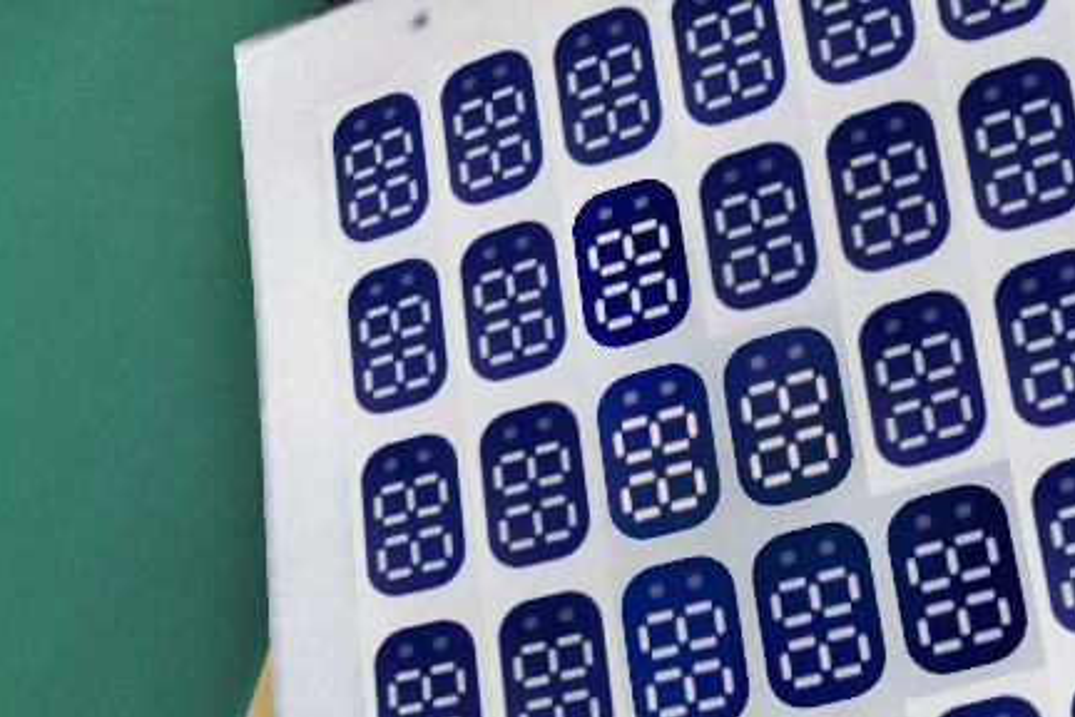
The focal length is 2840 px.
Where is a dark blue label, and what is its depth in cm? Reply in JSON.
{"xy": [685, 648], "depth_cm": 30.3}
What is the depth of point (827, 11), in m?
0.319
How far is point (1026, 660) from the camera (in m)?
0.287
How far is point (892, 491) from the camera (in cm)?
29.9
